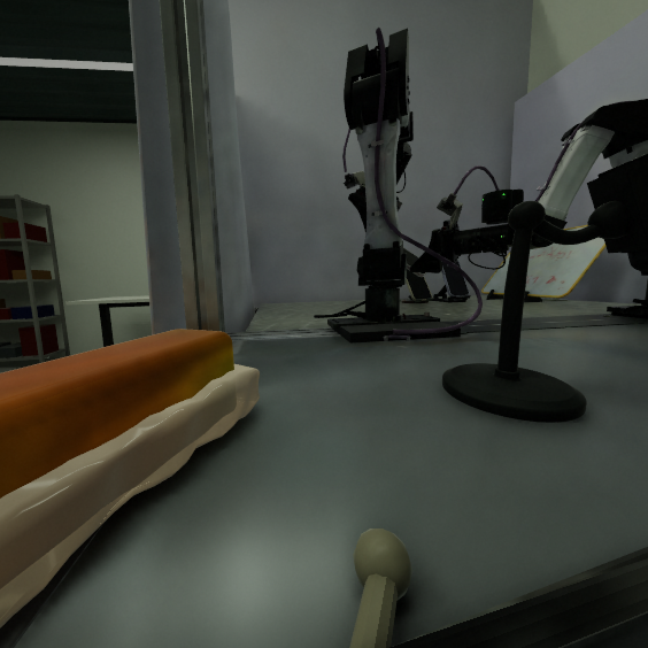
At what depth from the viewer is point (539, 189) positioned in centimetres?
65.0

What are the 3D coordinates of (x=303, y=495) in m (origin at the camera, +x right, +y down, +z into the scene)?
(-0.012, 0.086, 0.145)

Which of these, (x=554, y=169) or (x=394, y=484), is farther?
(x=554, y=169)

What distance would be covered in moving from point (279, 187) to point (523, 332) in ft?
3.506

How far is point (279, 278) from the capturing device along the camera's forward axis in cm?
125.7

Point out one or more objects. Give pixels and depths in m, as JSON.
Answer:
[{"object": "tall black holder", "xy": [541, 396], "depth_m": 0.230}]

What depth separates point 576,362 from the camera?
1.152 ft

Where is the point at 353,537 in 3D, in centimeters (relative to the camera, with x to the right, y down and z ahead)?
(1.1, 9.0, 12.4)

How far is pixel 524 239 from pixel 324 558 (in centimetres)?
25.6

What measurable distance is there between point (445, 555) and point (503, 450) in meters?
0.092

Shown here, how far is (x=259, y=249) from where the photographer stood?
122.9 cm

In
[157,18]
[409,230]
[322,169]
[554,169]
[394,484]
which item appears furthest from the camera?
[409,230]

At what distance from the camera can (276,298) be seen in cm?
125.8

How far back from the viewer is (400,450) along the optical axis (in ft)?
0.600

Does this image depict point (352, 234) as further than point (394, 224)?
Yes

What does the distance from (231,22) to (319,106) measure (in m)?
0.474

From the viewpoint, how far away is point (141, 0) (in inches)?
8.46

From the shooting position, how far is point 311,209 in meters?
1.239
